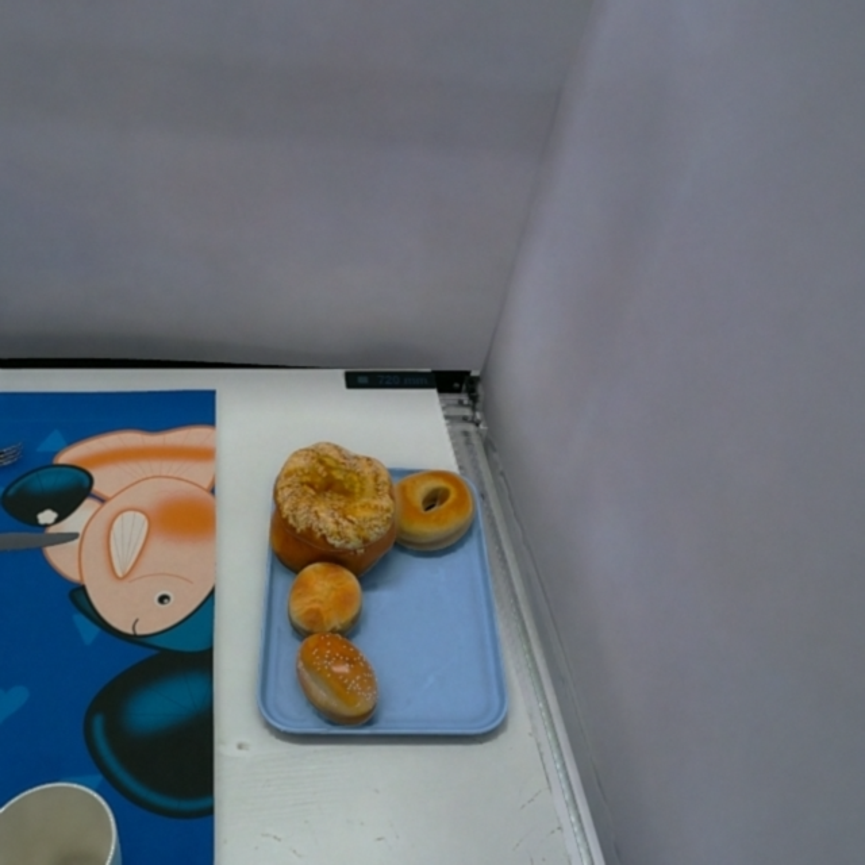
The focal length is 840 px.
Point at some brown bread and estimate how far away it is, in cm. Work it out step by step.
Location: (330, 525)
Opposite edges: (274, 507), (394, 512)
Apparent span = sqrt((394 - 274)^2 + (512 - 507)^2) = 120 px
True span: about 11.3 cm
Distance = focal length * true span / apparent span = 840 * 11.3 / 120 = 79.1 cm
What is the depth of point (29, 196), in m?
0.847
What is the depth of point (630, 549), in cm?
72.4
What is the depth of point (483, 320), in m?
1.052
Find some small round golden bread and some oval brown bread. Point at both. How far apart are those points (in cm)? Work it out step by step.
Small round golden bread: pixel (322, 604), depth: about 76.0 cm
Oval brown bread: pixel (343, 675), depth: about 70.9 cm
Difference in the image plane: about 5.5 cm
Depth difference = 76.0 - 70.9 = 5.1 cm
Straight-line distance = sqrt(difference in the image plane^2 + depth difference^2) = sqrt(5.5^2 + 5.1^2) = 7.5 cm
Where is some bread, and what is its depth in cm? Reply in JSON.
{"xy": [456, 503], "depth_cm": 88.4}
